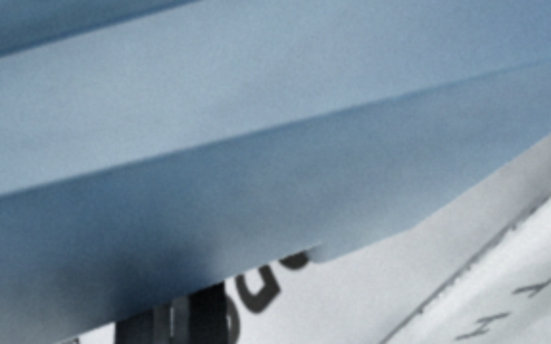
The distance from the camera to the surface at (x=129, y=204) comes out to 2.9 inches.
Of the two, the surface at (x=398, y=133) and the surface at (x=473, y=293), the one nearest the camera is the surface at (x=398, y=133).
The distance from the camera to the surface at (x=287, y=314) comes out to 8.5 inches.
